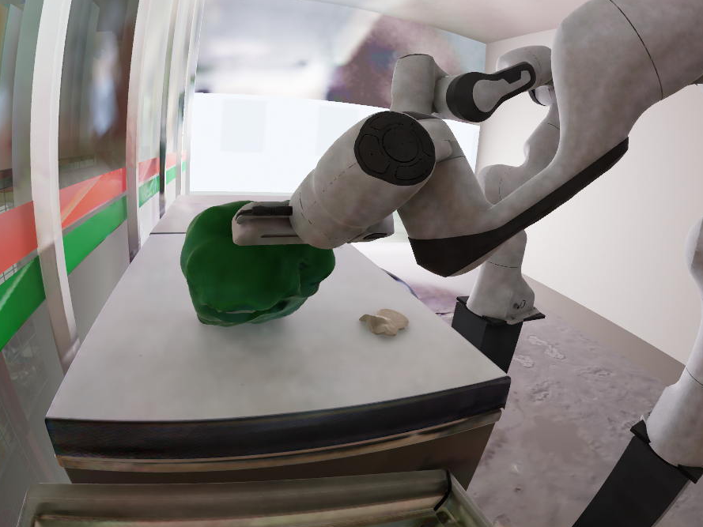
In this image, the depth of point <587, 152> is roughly 26.8 cm.
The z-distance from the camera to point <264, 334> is 72.8 cm.
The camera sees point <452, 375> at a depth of 66.3 cm.
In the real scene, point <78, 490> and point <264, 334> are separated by 45.7 cm, point to point.
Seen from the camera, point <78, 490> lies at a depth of 34.2 cm.
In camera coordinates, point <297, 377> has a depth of 61.3 cm.
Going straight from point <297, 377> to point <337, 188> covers 39.7 cm.
